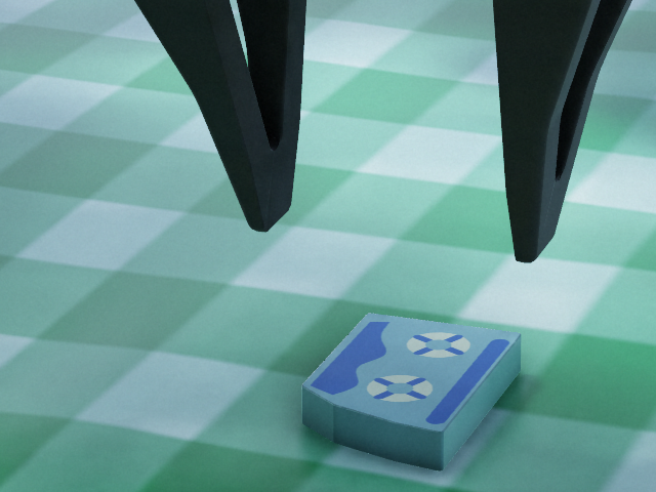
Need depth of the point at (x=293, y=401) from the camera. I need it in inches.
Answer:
Roughly 22.9 inches.
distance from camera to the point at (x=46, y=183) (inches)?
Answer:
Roughly 27.3 inches.
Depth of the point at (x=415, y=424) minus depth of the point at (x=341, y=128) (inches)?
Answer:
Roughly -7.1 inches.
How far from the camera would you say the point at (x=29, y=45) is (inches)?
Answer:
Roughly 31.1 inches.
